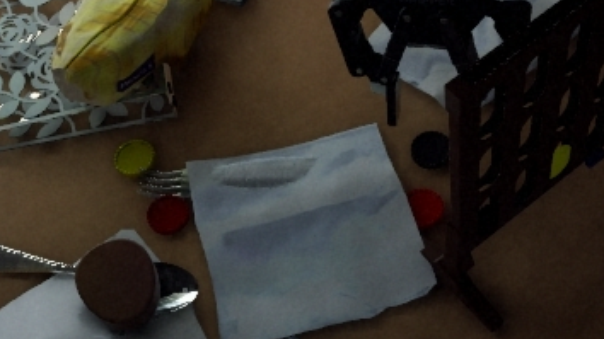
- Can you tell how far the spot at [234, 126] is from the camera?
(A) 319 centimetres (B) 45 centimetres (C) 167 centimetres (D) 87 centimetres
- D
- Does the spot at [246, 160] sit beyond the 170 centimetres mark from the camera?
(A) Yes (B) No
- B
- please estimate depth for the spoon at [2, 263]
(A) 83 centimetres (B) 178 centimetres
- A
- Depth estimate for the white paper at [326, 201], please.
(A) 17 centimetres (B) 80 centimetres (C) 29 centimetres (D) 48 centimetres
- B
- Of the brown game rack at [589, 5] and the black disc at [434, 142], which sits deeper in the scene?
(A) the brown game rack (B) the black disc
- B
